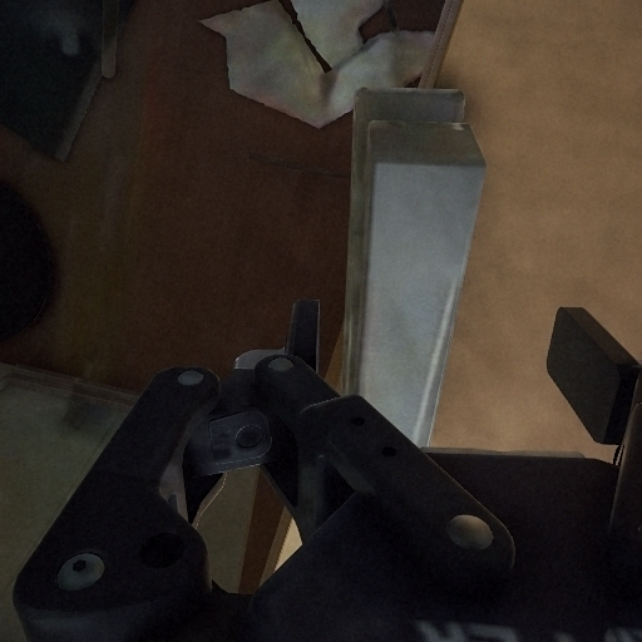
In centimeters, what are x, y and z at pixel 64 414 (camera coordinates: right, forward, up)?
(-47.7, 103.3, -17.4)

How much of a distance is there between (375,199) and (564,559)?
103mm

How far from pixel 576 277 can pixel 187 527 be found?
197 millimetres

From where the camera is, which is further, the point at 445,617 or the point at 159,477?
the point at 159,477

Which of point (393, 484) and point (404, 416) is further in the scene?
point (404, 416)

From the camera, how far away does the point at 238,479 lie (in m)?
1.001

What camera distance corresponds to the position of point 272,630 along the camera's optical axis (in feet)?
0.220

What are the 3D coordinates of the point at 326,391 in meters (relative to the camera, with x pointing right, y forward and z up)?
(0.001, 0.109, -0.014)

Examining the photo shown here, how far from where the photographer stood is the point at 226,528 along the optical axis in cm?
89.0

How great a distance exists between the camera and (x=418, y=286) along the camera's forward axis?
0.557 ft

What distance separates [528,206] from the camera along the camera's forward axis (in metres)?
0.214

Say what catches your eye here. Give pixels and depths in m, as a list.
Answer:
- pale jagged sheet (267,50): 0.828 m
- stapler (429,220): 0.157 m

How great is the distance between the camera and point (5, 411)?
0.996 m

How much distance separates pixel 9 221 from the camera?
37.02 inches

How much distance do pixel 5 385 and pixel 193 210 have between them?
0.505 m

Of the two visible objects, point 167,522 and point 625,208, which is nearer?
point 167,522

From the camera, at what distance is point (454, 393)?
0.812ft
